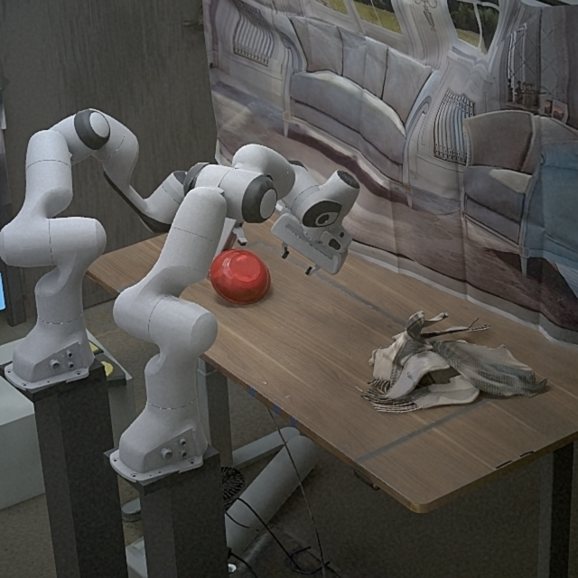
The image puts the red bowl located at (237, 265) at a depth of 14.4 feet.
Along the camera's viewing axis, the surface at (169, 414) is 12.1 feet out.
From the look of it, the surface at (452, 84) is 13.5 feet from the camera.
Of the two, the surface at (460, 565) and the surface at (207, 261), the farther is the surface at (460, 565).
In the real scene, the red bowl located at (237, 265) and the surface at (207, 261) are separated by 2.6 feet, point to point.
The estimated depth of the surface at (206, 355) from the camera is 13.8 feet.
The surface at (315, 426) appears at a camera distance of 12.8 feet.
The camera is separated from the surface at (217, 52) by 16.2 feet.
